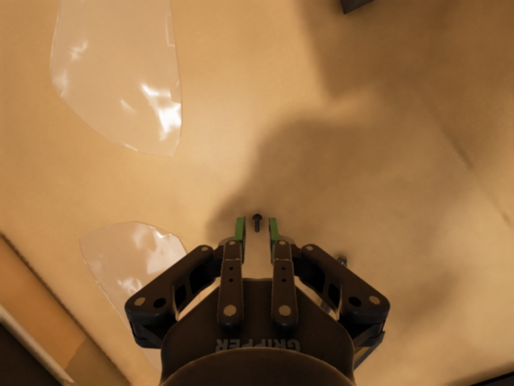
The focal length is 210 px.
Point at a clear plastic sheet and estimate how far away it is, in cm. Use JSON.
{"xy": [106, 46], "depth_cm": 15.8}
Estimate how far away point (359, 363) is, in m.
0.266
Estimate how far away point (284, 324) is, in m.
0.088
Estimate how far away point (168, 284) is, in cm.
11.3
